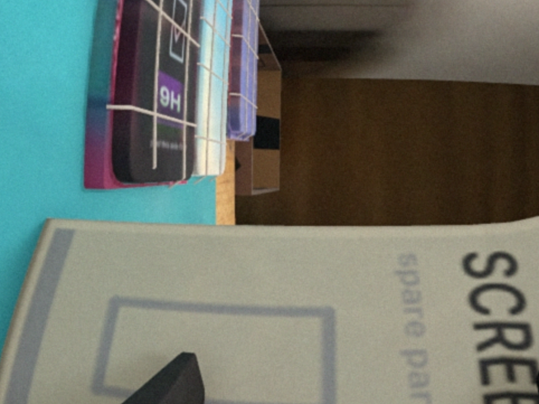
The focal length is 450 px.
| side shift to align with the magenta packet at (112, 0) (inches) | 3.6 left |
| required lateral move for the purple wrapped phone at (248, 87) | left |
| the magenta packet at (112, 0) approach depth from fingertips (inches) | 3.8 |
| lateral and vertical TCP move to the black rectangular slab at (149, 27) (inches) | 3.2 left, then 2.5 up |
